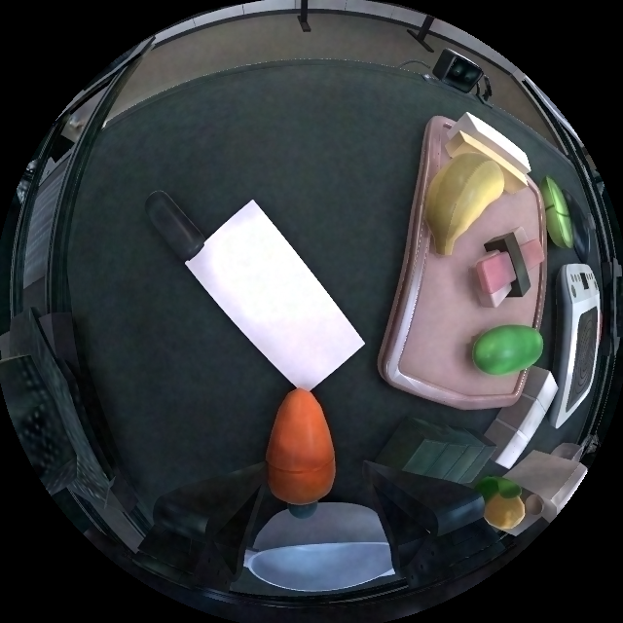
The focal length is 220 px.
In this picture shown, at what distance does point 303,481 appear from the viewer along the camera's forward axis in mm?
92

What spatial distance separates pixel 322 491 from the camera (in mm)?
96

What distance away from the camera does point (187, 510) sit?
3.9 cm

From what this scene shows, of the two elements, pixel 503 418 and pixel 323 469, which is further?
pixel 503 418

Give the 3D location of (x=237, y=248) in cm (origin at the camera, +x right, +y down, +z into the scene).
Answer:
(-4.1, -3.4, 11.2)

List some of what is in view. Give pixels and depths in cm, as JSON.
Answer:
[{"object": "white kitchen appliance", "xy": [560, 296], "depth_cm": 11.7}, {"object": "white box", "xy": [512, 427], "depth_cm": 11.0}, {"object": "white flat utensil", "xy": [241, 278], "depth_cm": 11.3}, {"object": "green cucumber", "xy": [512, 346], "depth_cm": 9.4}, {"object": "orange carrot", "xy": [310, 458], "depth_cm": 9.5}]

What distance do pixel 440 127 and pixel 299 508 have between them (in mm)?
288

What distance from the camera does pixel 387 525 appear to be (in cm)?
6.1

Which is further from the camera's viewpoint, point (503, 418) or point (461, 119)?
point (503, 418)

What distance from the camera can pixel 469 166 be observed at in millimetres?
80

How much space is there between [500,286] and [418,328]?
0.061 metres

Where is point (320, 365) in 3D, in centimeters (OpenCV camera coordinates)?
(0.5, 3.0, 12.1)

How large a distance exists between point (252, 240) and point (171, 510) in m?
0.124

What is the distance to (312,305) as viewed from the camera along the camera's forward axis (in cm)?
11.8

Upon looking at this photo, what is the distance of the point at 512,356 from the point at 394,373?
0.080 metres

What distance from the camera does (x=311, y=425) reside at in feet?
0.326

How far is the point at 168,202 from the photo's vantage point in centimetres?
10.4
